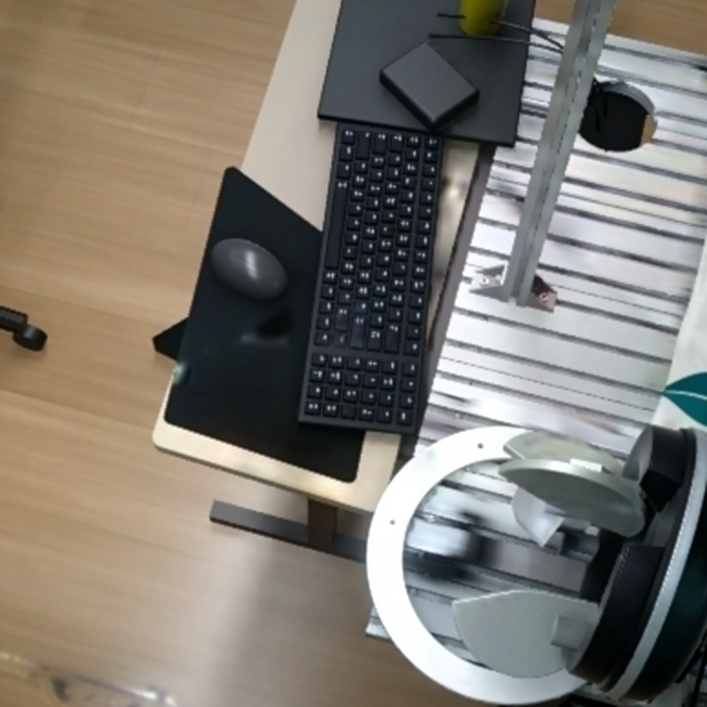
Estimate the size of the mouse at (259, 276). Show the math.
Physical size ≈ 9.6 cm
Edge pixels: (215, 247), (285, 294)
Size in the image = √((285 - 215)² + (294 - 247)²) = 84 px
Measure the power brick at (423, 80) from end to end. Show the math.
Physical size ≈ 10.1 cm
Edge pixels: (400, 56), (458, 115)
Size in the image = √((458 - 400)² + (115 - 56)²) = 83 px
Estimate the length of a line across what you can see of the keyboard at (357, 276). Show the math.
Physical size ≈ 12.6 cm
Edge pixels: (317, 272), (429, 285)
Size in the image = √((429 - 317)² + (285 - 272)²) = 113 px
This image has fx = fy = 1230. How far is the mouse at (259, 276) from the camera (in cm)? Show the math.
Distance from the camera = focal length × physical size / size in the image = 1230 × 9.6 / 84 = 140.6 cm
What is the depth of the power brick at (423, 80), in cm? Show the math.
Distance from the camera = focal length × physical size / size in the image = 1230 × 10.1 / 83 = 149.7 cm
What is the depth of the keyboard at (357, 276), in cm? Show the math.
Distance from the camera = focal length × physical size / size in the image = 1230 × 12.6 / 113 = 137.2 cm
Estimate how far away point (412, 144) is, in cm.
142.5
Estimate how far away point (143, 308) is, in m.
2.177
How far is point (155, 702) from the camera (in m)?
1.914
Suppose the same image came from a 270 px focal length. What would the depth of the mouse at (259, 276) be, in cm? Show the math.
Distance from the camera = focal length × physical size / size in the image = 270 × 9.6 / 84 = 30.9 cm
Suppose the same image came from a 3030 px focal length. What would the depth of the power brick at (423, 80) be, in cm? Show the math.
Distance from the camera = focal length × physical size / size in the image = 3030 × 10.1 / 83 = 368.7 cm
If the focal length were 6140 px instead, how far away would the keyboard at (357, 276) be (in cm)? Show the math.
Distance from the camera = focal length × physical size / size in the image = 6140 × 12.6 / 113 = 684.6 cm
